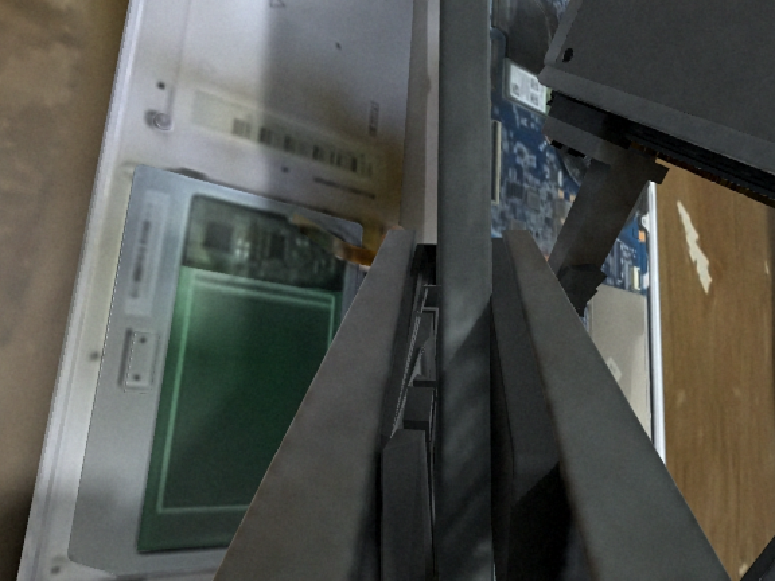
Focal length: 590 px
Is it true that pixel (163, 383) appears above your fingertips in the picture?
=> No.
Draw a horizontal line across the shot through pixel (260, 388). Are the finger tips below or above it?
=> In the shot, the finger tips are above pixel (260, 388).
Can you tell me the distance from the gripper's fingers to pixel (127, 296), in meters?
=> 0.101 meters, roughly.
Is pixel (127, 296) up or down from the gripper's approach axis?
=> The gripper should go down.
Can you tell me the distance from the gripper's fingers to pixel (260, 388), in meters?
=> 0.097 meters, roughly.
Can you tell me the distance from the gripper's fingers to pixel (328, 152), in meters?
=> 0.120 meters, roughly.
